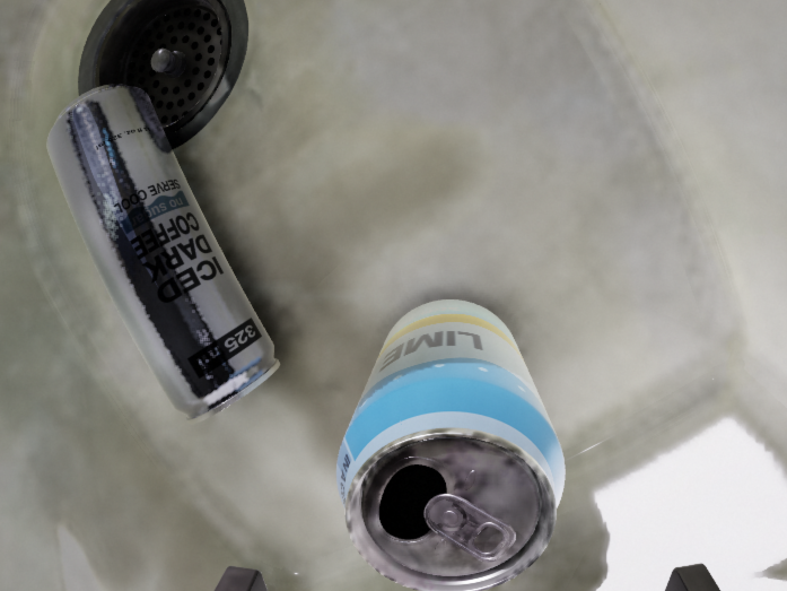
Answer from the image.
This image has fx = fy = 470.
Operator: How far across, left or right, is the coffee can @ (187, 277) from the jaws, in millimetres? Use signs: + is right.
Robot: -109
Operator: Find how much the coffee can @ (187, 277) is above or below the end effector axis, per the wrist camera. Give it in millimetres. Count down as positive.
Robot: -52
Operator: Is the spot at pixel (780, 540) located on the left relative to the gripper in this image? (yes/no)
Robot: no
Operator: Euclidean distance, fingertips → the sink strainer @ (182, 34), in millimetres?
Robot: 288
